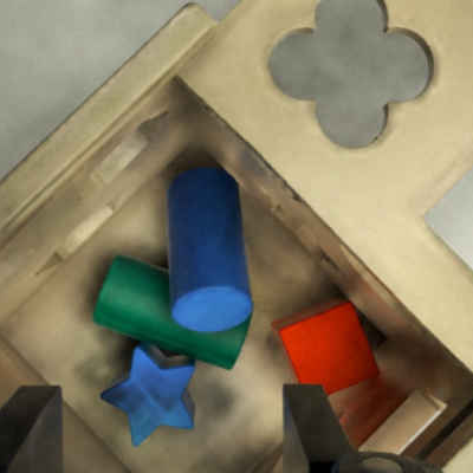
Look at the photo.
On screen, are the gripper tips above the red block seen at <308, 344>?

No.

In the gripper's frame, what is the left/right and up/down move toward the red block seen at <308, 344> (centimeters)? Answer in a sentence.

Go 4 cm to the right and 2 cm down.

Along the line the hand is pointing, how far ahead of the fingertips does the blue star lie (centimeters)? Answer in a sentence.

It's 14 cm.

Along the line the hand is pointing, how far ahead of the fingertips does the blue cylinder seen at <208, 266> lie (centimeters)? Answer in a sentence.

It's 14 cm.

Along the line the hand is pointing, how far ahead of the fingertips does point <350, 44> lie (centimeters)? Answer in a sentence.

It's 21 cm.

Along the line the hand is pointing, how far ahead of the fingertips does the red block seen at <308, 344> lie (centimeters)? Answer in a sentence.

It's 14 cm.

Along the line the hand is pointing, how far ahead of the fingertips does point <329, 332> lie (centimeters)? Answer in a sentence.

It's 15 cm.

